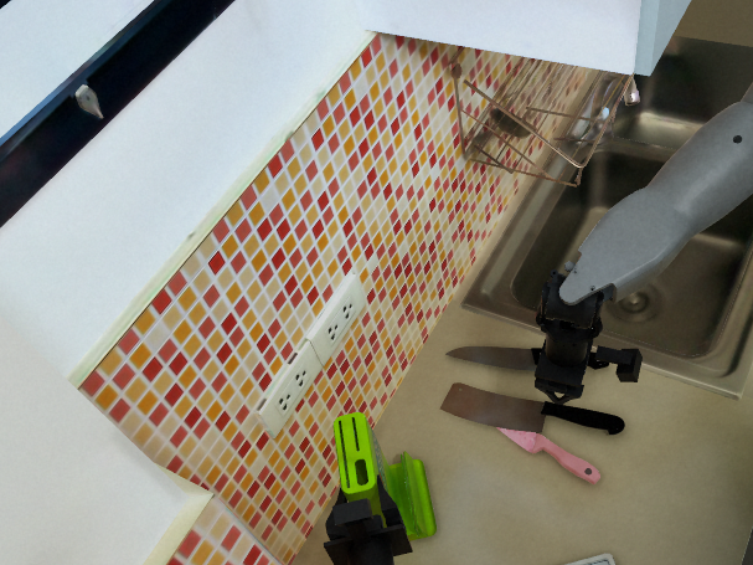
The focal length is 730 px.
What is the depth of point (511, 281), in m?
1.393
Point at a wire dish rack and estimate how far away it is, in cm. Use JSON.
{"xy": [505, 121], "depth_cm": 124.0}
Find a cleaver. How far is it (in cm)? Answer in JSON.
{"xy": [472, 404], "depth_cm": 123.7}
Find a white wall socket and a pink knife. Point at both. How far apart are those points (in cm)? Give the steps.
White wall socket: pixel (298, 370), depth ≈ 95.4 cm
Pink knife: pixel (576, 463), depth ≈ 112.9 cm
Offset across the image ≈ 43.4 cm
Depth offset = 112.9 - 95.4 = 17.5 cm
Total distance = sqrt(offset across the image^2 + depth offset^2) = sqrt(43.4^2 + 17.5^2) = 46.8 cm
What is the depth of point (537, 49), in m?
0.774
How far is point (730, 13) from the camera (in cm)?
173.1
